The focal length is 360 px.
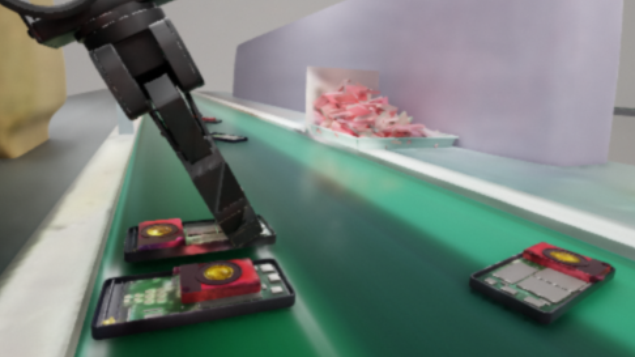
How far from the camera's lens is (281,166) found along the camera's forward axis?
1.918 ft

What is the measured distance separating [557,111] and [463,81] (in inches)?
7.93

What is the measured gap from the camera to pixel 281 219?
0.360 meters

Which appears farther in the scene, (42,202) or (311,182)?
(311,182)

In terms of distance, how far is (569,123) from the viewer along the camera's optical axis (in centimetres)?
64.5

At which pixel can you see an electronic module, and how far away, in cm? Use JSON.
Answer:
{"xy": [528, 290], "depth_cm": 24.4}

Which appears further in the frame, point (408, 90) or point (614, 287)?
point (408, 90)

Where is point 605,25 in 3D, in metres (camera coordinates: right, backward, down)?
(0.494, -0.642, -0.264)

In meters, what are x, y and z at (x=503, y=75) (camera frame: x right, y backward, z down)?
(0.357, -0.710, -0.200)

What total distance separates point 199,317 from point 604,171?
0.702 m

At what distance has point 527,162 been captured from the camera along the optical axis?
2.224 ft

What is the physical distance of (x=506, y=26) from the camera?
2.307 ft

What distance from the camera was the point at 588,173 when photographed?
61.5cm

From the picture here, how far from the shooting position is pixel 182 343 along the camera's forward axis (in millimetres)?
184

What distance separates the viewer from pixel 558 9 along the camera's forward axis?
0.632m

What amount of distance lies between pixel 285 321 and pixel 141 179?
0.347 m

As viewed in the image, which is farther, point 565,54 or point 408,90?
point 408,90

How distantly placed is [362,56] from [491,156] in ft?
1.883
